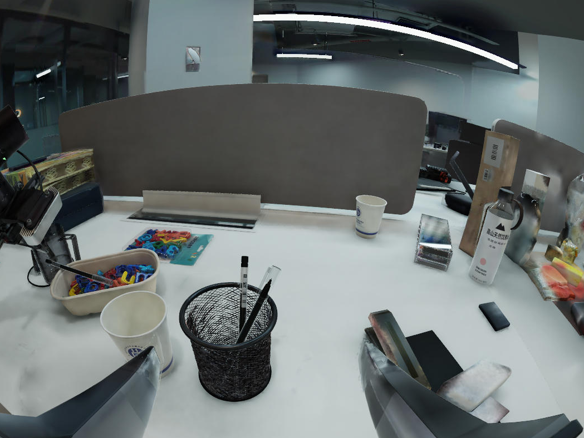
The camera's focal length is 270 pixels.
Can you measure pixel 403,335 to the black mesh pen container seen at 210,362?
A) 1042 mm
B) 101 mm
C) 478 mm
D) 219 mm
D
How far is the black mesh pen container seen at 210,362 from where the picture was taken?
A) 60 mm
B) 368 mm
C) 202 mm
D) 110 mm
C
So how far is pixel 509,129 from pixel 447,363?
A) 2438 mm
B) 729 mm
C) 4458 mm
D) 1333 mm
B
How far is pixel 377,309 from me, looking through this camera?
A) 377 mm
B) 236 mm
A
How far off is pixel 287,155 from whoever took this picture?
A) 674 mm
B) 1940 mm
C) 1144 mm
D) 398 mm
A
